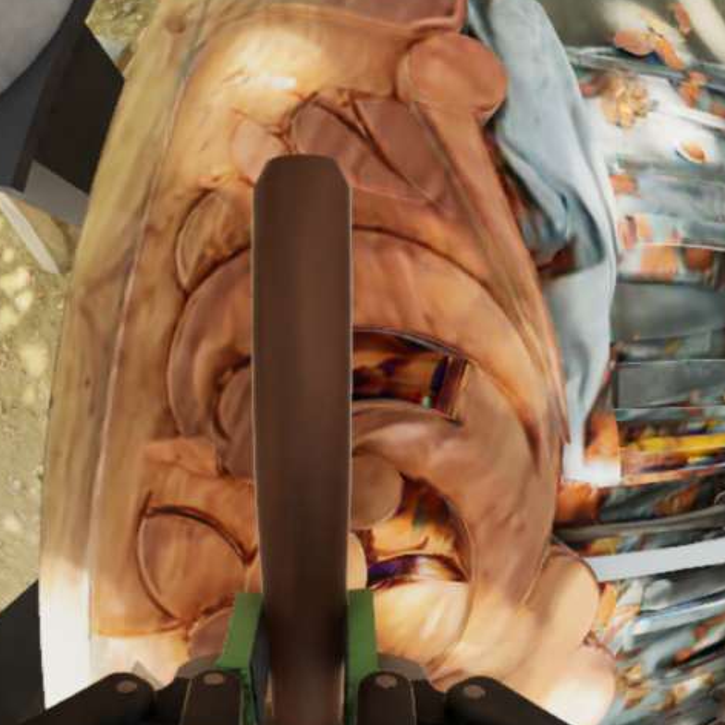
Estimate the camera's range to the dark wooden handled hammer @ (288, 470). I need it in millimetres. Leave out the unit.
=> 116
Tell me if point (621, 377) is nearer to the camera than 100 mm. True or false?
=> false
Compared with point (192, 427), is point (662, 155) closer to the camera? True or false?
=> false
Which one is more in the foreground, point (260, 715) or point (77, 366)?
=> point (260, 715)
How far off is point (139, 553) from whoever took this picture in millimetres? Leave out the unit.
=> 164
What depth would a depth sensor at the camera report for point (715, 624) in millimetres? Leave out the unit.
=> 233
